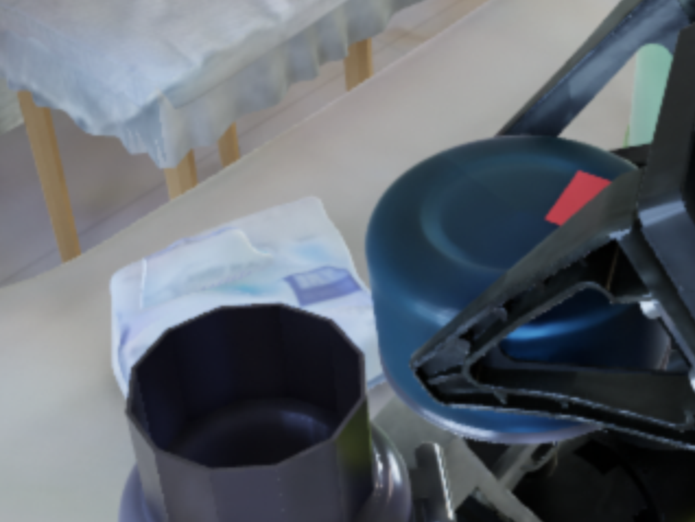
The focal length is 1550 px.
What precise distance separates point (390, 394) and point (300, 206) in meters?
0.10

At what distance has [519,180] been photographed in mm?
361

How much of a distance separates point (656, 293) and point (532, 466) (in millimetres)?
253

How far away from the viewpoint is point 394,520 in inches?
16.72

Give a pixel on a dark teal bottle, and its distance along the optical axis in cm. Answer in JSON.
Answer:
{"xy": [296, 485], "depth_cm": 39.3}

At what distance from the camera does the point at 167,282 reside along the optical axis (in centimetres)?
70.2

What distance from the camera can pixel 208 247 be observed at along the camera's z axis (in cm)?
70.8

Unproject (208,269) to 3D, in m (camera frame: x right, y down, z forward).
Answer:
(-0.063, 0.004, 0.708)

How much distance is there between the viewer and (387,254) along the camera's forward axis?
346 millimetres

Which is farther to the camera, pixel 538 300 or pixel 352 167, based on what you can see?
pixel 352 167

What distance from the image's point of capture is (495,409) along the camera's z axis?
33.3 centimetres

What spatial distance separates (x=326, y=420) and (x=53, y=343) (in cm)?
37.0

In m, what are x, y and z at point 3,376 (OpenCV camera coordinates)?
(-0.171, 0.058, 0.774)

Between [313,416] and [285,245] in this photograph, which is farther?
[285,245]

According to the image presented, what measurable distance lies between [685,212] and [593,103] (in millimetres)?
664

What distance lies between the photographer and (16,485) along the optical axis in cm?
71.7

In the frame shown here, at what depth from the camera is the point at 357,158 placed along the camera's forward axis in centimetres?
89.5
